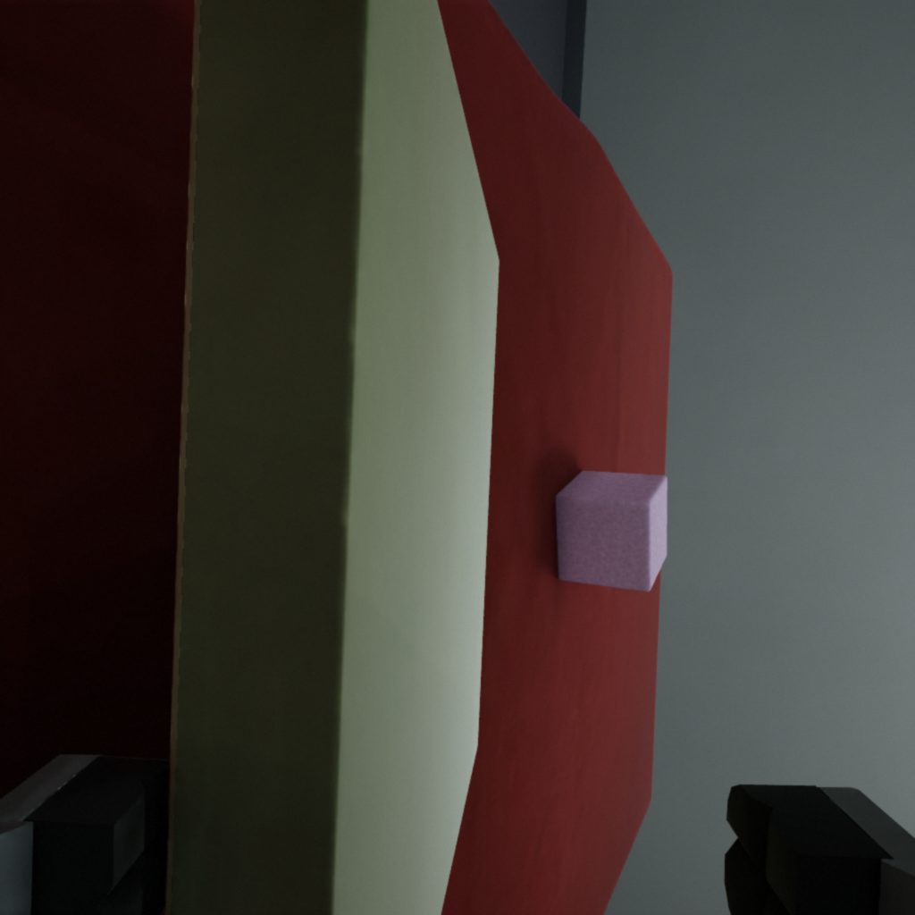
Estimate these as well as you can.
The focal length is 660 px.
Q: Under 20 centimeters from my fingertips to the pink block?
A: No.
